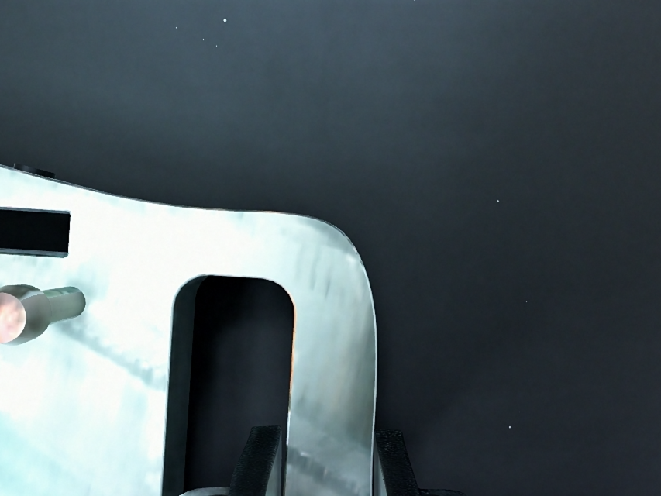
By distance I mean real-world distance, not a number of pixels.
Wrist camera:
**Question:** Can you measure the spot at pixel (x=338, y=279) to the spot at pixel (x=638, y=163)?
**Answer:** 10.2 centimeters

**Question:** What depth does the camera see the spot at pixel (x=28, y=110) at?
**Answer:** 14.8 centimeters

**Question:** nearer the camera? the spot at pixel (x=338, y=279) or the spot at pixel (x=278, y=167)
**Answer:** the spot at pixel (x=338, y=279)

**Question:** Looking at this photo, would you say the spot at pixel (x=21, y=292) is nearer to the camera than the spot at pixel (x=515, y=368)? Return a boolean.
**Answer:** true

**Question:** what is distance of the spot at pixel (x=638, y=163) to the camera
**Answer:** 15.7 centimeters

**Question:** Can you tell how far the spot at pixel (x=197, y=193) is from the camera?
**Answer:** 15.1 centimeters

